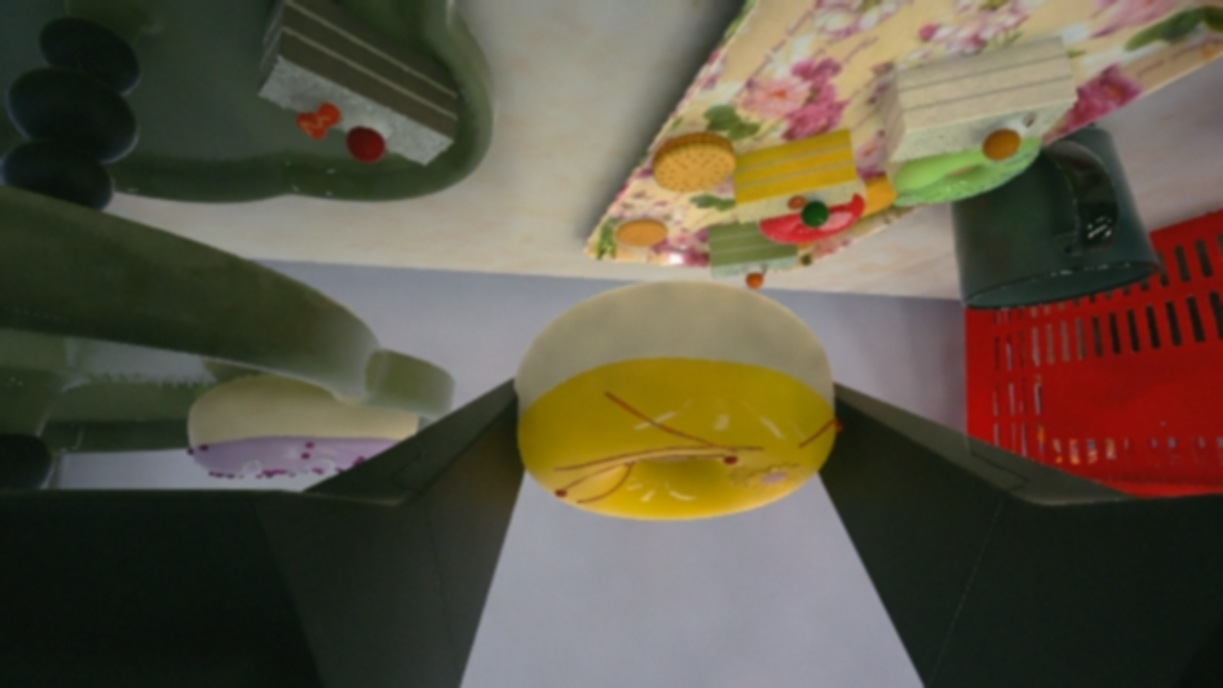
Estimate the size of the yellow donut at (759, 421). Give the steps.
Real size ≈ 5.7 cm
Edges: (518, 412), (832, 387)
Size in the image = √((832 − 518)² + (412 − 387)²) = 315 px
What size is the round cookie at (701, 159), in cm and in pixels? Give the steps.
Real size ≈ 4.6 cm
Edges: (653, 172), (733, 152)
Size in the image = √((733 − 653)² + (172 − 152)²) = 82 px
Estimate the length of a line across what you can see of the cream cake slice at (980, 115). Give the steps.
Real size ≈ 4.8 cm
Edges: (967, 55), (990, 160)
Size in the image = √((990 − 967)² + (160 − 55)²) = 107 px
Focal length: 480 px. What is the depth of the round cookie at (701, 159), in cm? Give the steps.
Distance from the camera = focal length × real size / size in the image = 480 × 4.6 / 82 = 26.9 cm
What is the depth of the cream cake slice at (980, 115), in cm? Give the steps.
Distance from the camera = focal length × real size / size in the image = 480 × 4.8 / 107 = 21.5 cm
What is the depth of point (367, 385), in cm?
12.7
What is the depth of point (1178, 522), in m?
0.042
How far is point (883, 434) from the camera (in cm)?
7.9
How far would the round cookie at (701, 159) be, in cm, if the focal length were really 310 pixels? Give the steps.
Distance from the camera = focal length × real size / size in the image = 310 × 4.6 / 82 = 17.4 cm
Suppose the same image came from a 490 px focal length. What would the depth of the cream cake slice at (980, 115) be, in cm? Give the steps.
Distance from the camera = focal length × real size / size in the image = 490 × 4.8 / 107 = 22.0 cm
